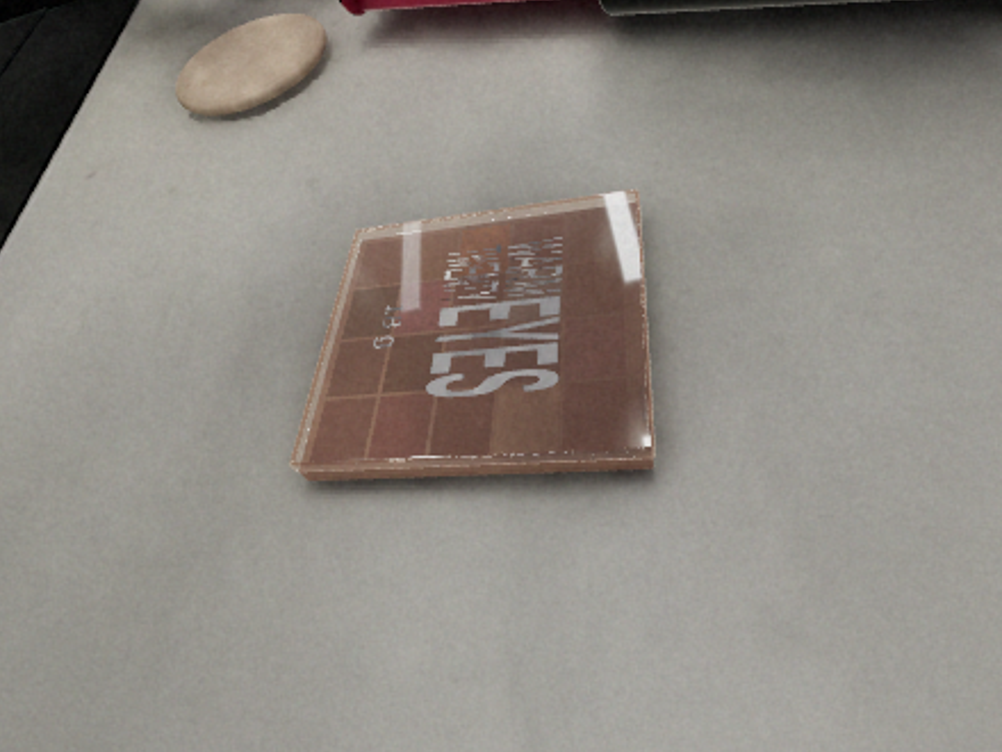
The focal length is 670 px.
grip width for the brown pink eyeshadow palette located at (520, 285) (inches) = 4
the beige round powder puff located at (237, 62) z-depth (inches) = 15
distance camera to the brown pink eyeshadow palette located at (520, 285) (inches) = 9
